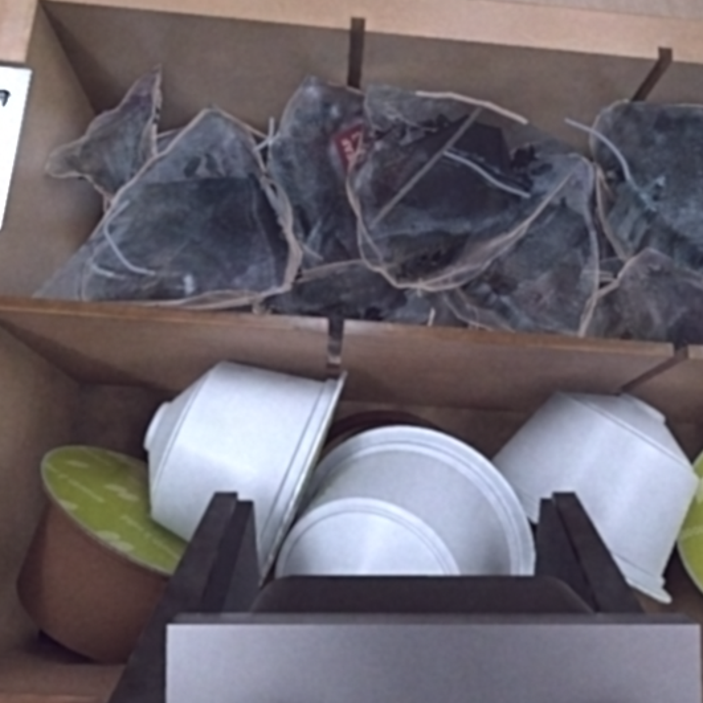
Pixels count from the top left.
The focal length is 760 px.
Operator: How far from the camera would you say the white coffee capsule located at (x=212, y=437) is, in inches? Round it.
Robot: 6 in
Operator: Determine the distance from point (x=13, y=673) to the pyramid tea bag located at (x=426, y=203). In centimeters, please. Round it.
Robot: 12 cm
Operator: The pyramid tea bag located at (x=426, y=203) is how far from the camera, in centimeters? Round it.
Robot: 16 cm
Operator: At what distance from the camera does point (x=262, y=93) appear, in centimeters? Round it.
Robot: 19 cm
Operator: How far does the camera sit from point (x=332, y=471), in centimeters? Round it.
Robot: 17 cm
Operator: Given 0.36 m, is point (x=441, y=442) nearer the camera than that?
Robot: yes
